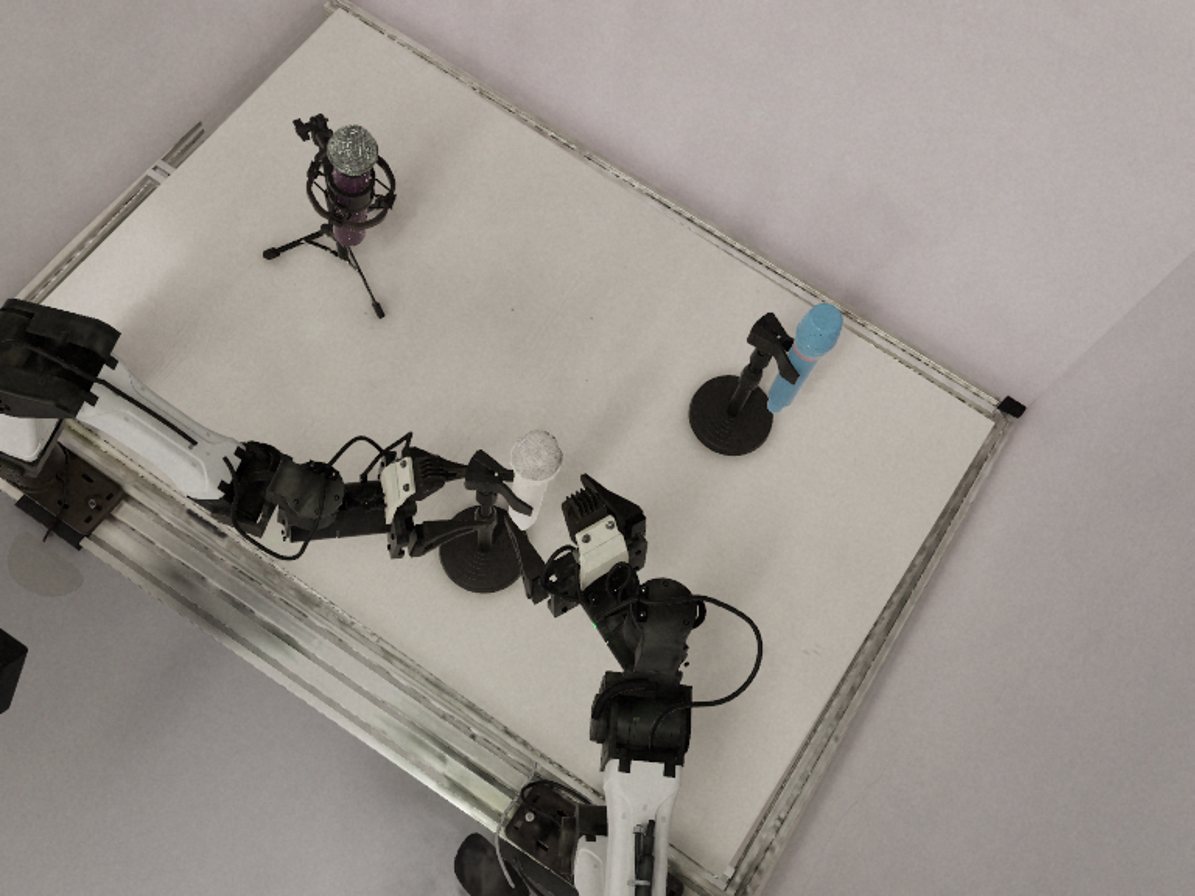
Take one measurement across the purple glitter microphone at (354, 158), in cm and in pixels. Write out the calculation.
Physical span ≈ 5.0 cm
Edges: (328, 158), (378, 158)
Span in the image = 378 - 328 = 50 px
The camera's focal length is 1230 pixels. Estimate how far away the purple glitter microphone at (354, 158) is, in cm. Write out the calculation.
Distance = focal length · physical span / span in the image = 1230 · 5.0 / 50 = 123.0 cm
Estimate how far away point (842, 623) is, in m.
1.530
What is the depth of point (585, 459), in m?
1.575
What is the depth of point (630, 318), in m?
1.654
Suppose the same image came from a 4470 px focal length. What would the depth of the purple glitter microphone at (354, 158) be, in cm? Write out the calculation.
Distance = focal length · physical span / span in the image = 4470 · 5.0 / 50 = 447.0 cm
